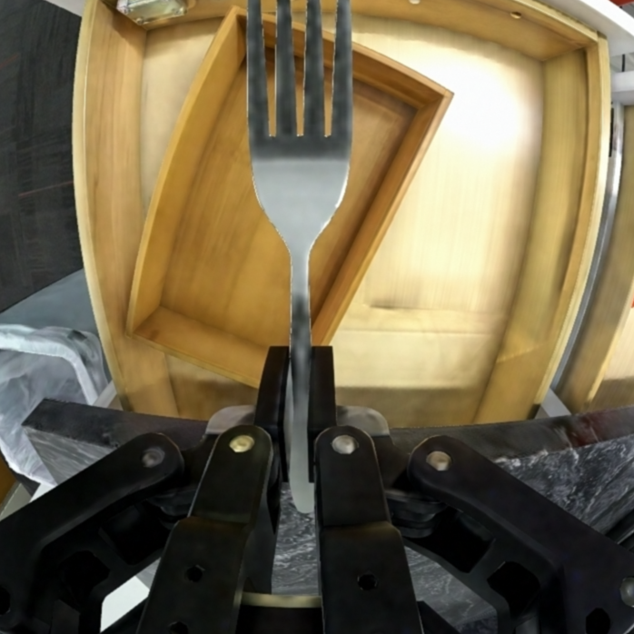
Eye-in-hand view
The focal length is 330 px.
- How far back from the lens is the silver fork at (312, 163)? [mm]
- 79 millimeters, roughly.
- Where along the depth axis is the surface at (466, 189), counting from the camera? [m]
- 0.248 meters.
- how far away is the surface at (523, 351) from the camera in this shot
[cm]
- Depth: 27.0 centimeters.
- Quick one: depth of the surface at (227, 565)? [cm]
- It's about 3.4 centimeters away.
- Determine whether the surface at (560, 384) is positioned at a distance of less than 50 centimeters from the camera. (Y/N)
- Y
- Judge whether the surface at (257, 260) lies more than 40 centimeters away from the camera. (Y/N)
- N
